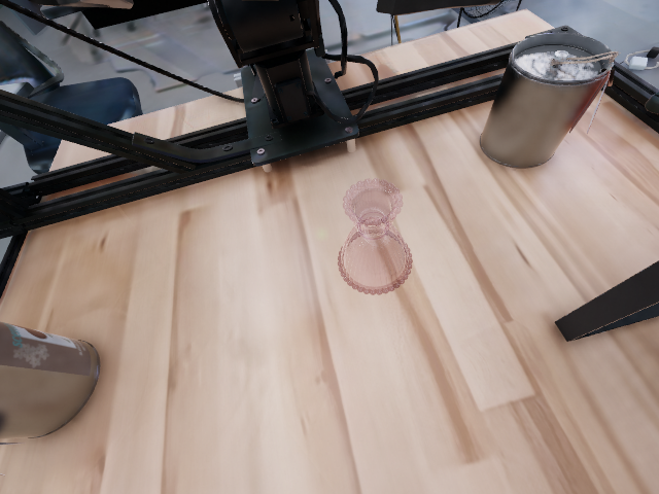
Need the closer of the point at column 95, row 329 and the point at column 8, row 266 to the camera.
Answer: The point at column 95, row 329 is closest.
Calculate the distance from the point at column 95, row 329 to the pink glass candlestick holder at column 372, row 239.
Answer: 27.7 cm
What's the depth of the pink glass candlestick holder at column 372, row 239 in this frame?
Answer: It's about 21.0 cm away.
What is the depth value of the point at column 586, row 107?
Answer: About 23.8 cm.
Please report the distance between the lens and the point at column 471, row 484.
Answer: 17.8 cm, roughly.
Give the 3D distance separating the point at column 474, row 1 and the point at column 471, row 484.
Answer: I'd say 24.6 cm.
I want to know how far the point at column 474, row 1 is from the camera.
Answer: The depth is 7.4 cm.
Of the point at column 515, row 490 and the point at column 459, row 313, which has the smaller depth?
Answer: Pretty sure it's the point at column 515, row 490.
